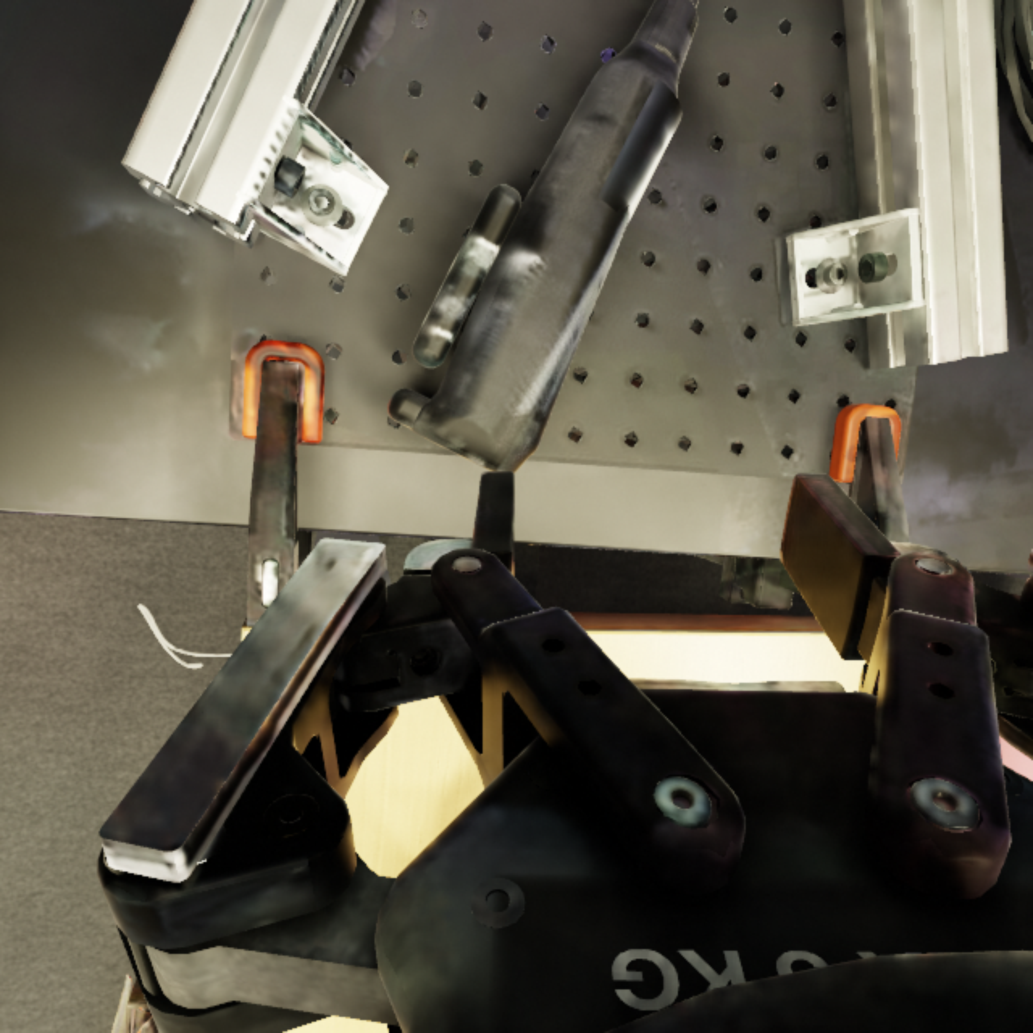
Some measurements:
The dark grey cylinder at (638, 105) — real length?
0.162 meters.
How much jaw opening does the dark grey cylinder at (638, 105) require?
0.052 meters.
